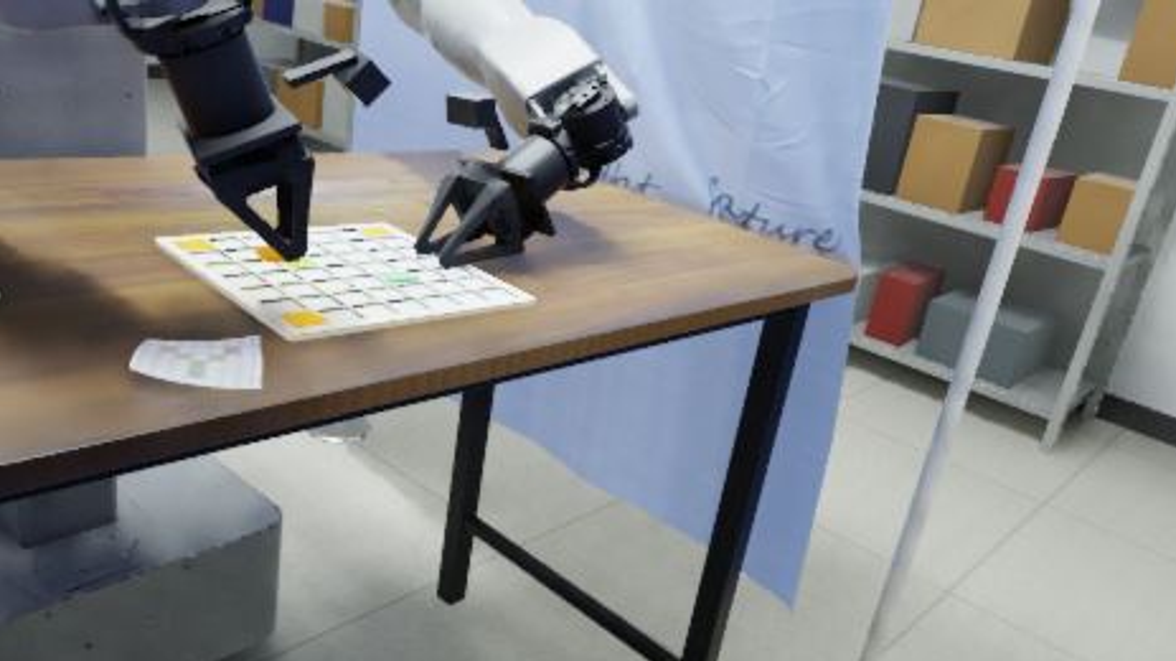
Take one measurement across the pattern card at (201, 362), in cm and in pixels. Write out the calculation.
Actual span ≈ 7.7 cm
Endpoints: (129, 362), (260, 362)
Apparent span = 260 − 129 = 131 px
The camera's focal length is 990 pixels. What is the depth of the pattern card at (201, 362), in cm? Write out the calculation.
Distance from the camera = focal length × actual span ÷ apparent span = 990 × 7.7 ÷ 131 = 58.2 cm
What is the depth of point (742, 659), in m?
1.635
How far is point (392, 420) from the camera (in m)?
2.238
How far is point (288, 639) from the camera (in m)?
1.507
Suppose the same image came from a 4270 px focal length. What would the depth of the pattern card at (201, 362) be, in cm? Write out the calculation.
Distance from the camera = focal length × actual span ÷ apparent span = 4270 × 7.7 ÷ 131 = 251.0 cm
